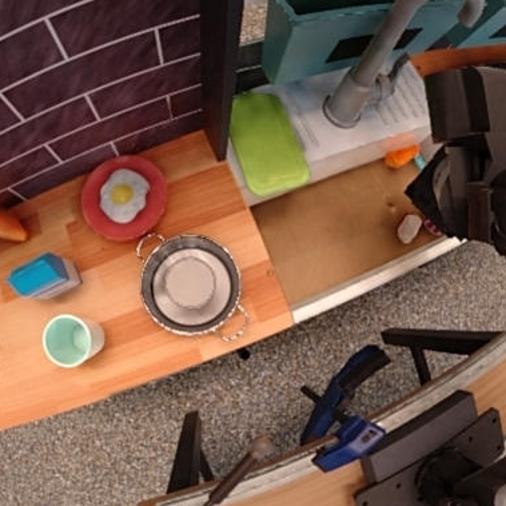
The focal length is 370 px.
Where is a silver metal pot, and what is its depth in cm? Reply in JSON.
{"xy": [198, 246], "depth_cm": 39.0}
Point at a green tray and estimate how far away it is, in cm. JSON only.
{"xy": [266, 158], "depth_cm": 40.0}
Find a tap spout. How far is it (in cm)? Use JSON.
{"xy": [386, 32], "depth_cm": 26.2}
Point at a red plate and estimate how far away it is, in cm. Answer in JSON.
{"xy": [140, 164], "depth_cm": 40.0}
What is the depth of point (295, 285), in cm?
49.1
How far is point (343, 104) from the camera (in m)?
0.38
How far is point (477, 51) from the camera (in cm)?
44.0
